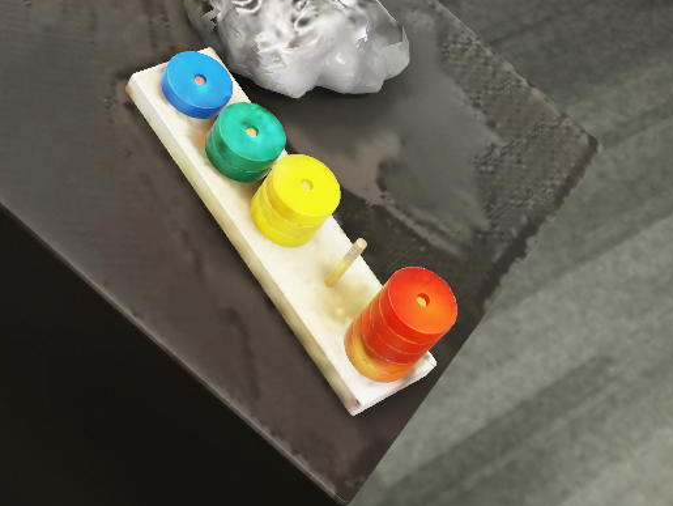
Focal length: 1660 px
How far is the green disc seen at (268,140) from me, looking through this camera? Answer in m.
Roughly 0.82 m.
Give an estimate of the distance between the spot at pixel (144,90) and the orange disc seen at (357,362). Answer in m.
Roughly 0.18 m.
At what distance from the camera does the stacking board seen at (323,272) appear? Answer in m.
Roughly 0.82 m.
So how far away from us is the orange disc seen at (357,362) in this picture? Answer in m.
Roughly 0.79 m.
